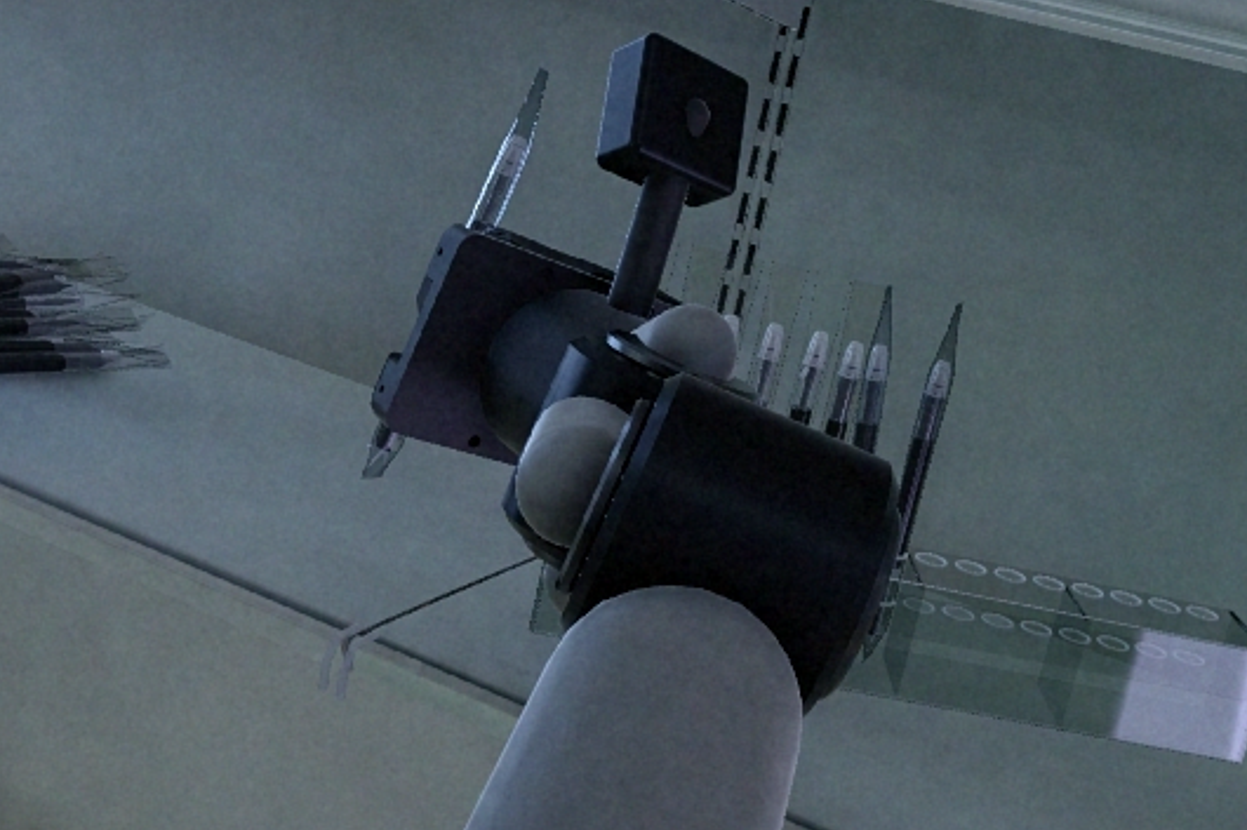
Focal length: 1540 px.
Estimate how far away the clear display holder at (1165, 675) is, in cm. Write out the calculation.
Physical span: about 6.8 cm
Edge pixels: (1046, 728), (1074, 578)
Apparent span = sqrt((1074 - 1046)^2 + (728 - 578)^2) = 153 px
Depth = focal length * physical span / apparent span = 1540 * 6.8 / 153 = 68.4 cm
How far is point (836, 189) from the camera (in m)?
0.781
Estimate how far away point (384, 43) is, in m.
0.873
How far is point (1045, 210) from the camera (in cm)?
74.2
